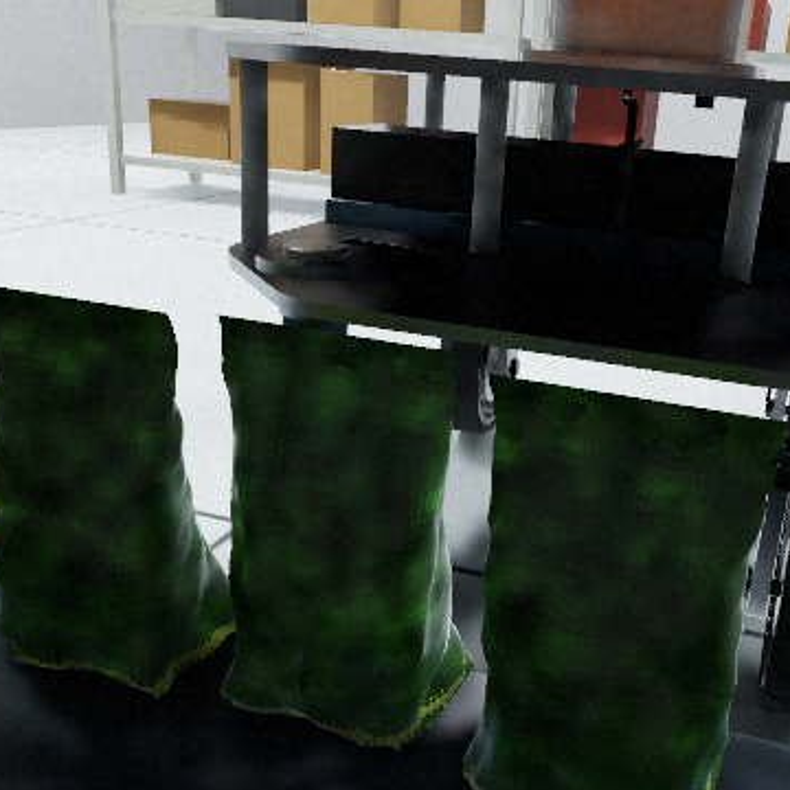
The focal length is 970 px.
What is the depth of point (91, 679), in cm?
51.1
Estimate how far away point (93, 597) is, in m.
0.487
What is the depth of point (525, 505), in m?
0.401
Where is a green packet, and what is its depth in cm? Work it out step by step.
Position in the image: (97, 536)
Edge pixels: (83, 300), (117, 679)
Span in pixels = √((117 − 83)² + (679 − 300)²) = 381 px
Actual span ≈ 19.4 cm
Depth = focal length × actual span / span in pixels = 970 × 19.4 / 381 = 49.4 cm
